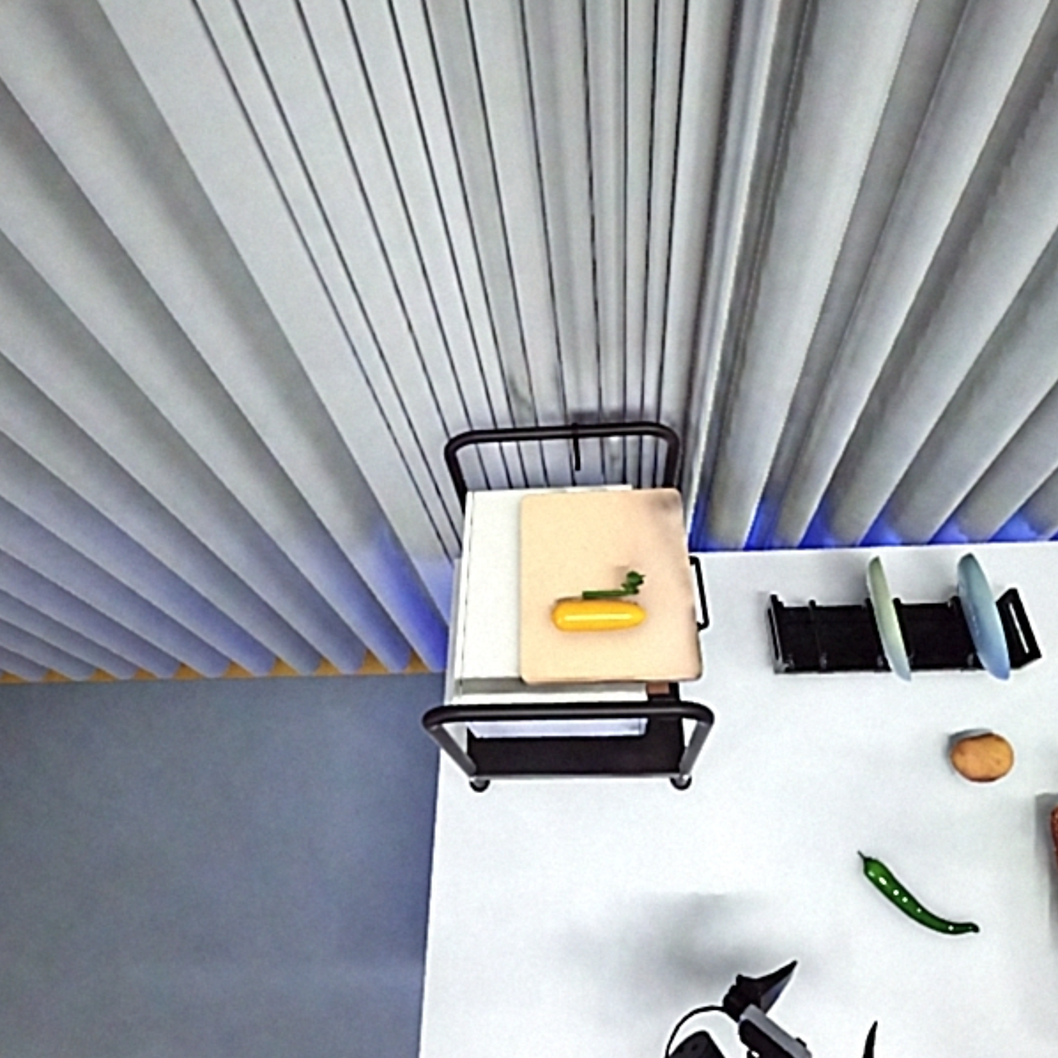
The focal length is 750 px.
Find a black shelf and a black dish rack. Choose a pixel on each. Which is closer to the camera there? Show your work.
Black shelf: at (482, 759), depth ≈ 113.0 cm
Black dish rack: at (834, 651), depth ≈ 125.8 cm
Compare the depths: 113.0 < 125.8
Answer: black shelf
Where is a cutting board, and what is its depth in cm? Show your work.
Pixel: (565, 528)
Opposite edges: (614, 490), (614, 682)
Size in pixels = 682 − 490 = 192 px
True size ≈ 27.3 cm
Distance = focal length × true size ÷ size in pixels = 750 × 27.3 ÷ 192 = 106.6 cm
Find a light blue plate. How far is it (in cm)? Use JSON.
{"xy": [986, 639], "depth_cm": 109.9}
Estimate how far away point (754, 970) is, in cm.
104.1
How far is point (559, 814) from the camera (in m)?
1.174
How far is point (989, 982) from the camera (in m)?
1.008
